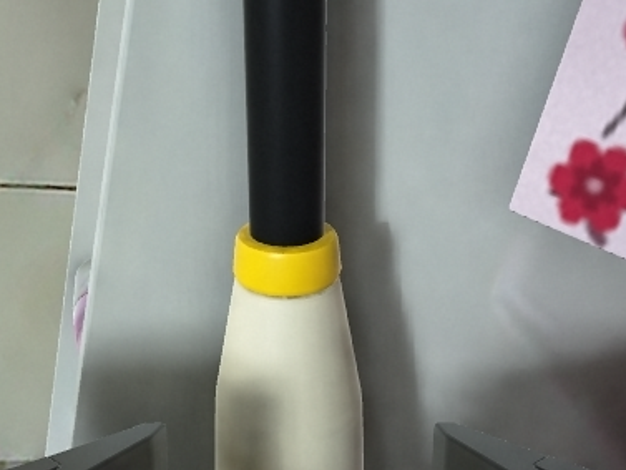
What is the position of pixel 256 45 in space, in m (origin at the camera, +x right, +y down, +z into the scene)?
(-0.009, -0.031, 0.141)

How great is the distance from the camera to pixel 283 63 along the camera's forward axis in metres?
0.141

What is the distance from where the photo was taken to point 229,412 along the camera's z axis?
0.542 feet

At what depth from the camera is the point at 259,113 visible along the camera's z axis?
14.6 centimetres

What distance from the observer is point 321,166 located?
15.2 centimetres

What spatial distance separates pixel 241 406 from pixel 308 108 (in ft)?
0.190

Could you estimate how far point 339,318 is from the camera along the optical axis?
0.531 ft

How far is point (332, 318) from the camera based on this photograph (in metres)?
0.160

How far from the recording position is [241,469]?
167mm

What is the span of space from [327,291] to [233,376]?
2.5cm

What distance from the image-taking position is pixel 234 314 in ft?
0.530

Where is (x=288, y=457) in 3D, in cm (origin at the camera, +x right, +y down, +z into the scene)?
(-0.5, 4.2, 16.2)

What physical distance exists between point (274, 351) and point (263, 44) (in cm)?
5.5

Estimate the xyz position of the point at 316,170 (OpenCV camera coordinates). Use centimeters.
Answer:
(0.1, -1.1, 15.1)

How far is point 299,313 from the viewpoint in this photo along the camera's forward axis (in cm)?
15.6
